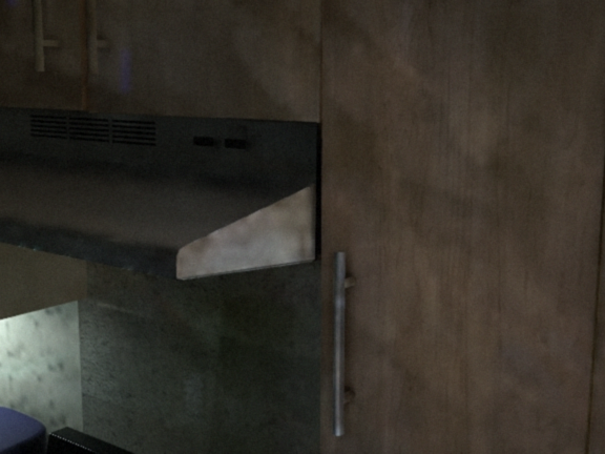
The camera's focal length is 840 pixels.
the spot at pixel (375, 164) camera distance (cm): 86.0
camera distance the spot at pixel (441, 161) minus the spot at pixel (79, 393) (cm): -89.3
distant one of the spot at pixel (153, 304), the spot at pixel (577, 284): spot at pixel (153, 304)
